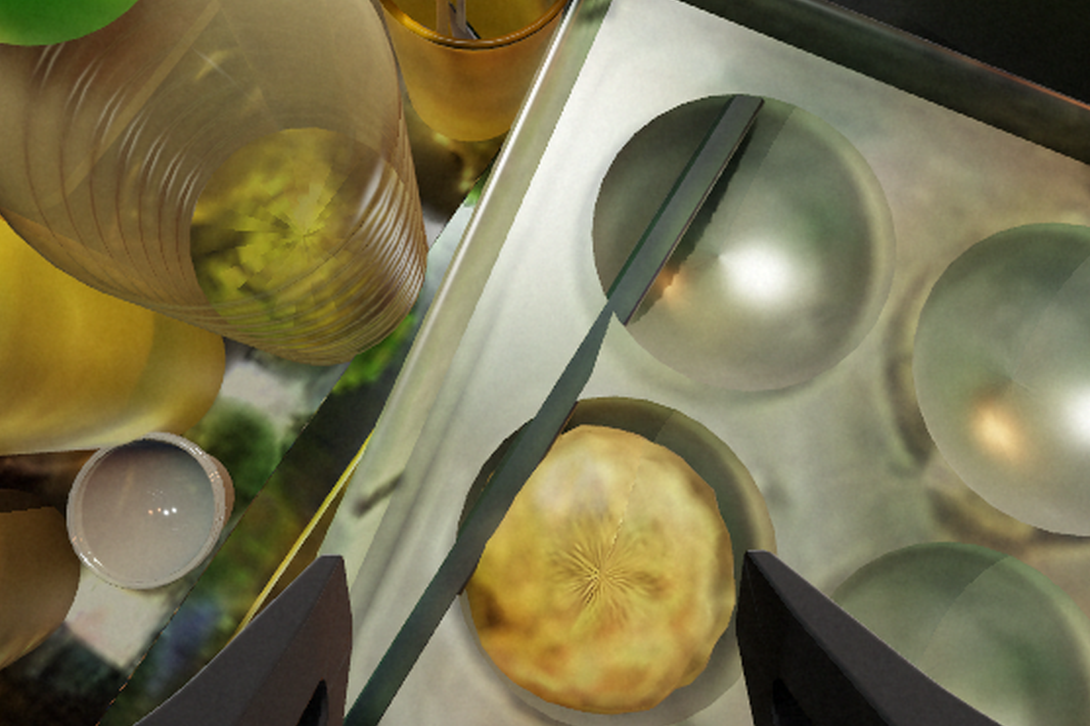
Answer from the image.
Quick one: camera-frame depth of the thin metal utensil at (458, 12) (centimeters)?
27.7
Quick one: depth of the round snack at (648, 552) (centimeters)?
16.1
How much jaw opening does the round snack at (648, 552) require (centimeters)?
4.8
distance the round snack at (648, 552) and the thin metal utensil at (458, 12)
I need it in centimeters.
18.9
